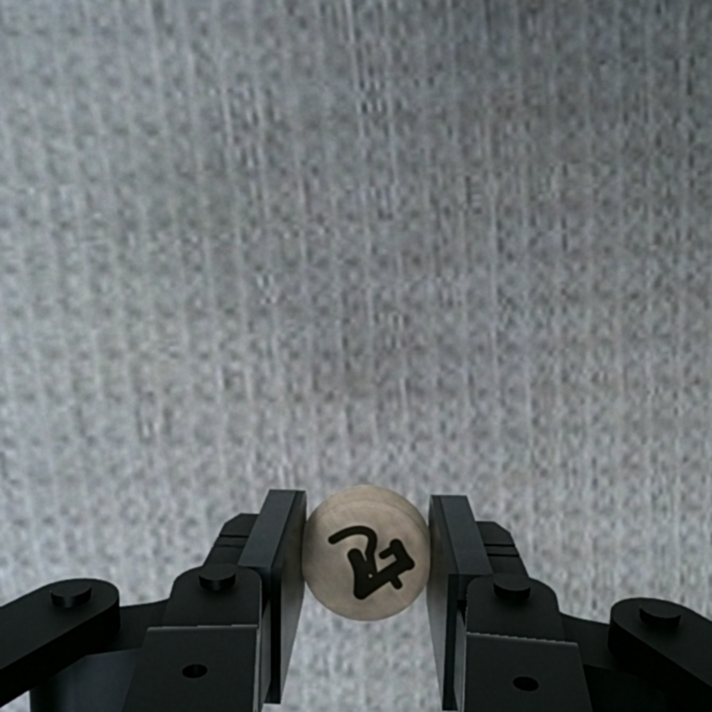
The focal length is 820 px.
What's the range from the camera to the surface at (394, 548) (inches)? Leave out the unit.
5.8
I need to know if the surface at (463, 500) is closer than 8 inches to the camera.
Yes.
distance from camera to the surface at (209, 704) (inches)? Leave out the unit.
3.0
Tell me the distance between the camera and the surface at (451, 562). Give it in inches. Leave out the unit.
4.8
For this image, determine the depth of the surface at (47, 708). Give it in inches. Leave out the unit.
4.1
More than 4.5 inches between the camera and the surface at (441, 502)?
Yes.
